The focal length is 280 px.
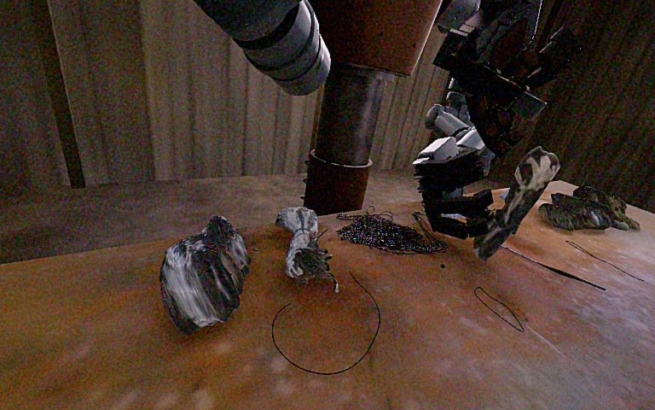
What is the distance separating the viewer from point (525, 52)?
16.06 inches

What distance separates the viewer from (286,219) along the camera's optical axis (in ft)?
1.356

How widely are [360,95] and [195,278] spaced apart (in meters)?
0.475

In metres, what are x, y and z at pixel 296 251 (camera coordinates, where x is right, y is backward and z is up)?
(-0.038, -0.344, -0.056)

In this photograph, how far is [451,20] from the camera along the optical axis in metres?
0.706

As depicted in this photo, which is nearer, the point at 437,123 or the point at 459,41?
the point at 459,41

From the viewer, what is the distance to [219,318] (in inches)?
10.36

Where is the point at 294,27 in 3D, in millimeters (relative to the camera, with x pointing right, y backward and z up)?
(-29, -249, 156)

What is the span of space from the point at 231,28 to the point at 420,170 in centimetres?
32.7

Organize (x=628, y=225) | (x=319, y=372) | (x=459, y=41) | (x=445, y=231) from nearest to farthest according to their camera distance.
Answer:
(x=319, y=372) → (x=459, y=41) → (x=445, y=231) → (x=628, y=225)

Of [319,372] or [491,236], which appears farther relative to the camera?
[491,236]

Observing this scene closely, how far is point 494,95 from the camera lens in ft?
1.062

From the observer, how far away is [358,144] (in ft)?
2.078

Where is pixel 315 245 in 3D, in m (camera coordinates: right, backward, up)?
(-0.015, -0.380, -0.054)

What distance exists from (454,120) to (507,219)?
0.437 meters

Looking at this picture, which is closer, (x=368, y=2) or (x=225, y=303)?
(x=225, y=303)

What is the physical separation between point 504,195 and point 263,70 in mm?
759

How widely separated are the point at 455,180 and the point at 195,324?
14.90 inches

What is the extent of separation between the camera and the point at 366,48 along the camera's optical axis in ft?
1.659

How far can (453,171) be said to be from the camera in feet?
1.368

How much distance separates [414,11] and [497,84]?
0.310m

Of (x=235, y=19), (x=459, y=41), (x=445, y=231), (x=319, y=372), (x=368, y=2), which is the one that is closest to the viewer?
(x=235, y=19)

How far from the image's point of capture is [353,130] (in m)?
0.615
